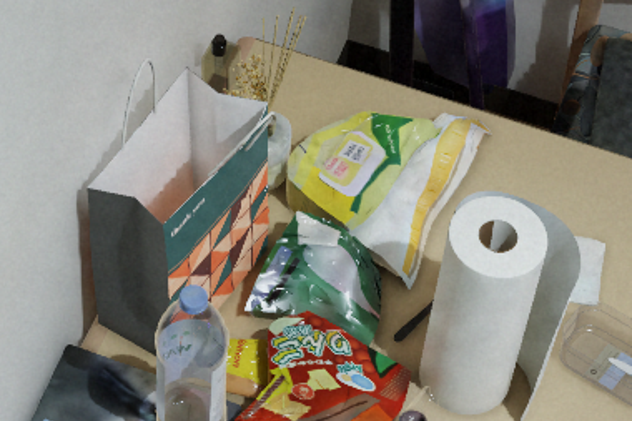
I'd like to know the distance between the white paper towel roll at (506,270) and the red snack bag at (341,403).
Between the white paper towel roll at (506,270) and the red snack bag at (341,403), the distance is 0.28 m.
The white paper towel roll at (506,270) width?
The estimated width of the white paper towel roll at (506,270) is 0.15 m.
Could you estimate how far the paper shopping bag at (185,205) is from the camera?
The distance from the camera to the paper shopping bag at (185,205) comes out to 2.26 m.
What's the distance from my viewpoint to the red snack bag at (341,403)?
Looking through the camera, the red snack bag at (341,403) is about 2.38 m away.
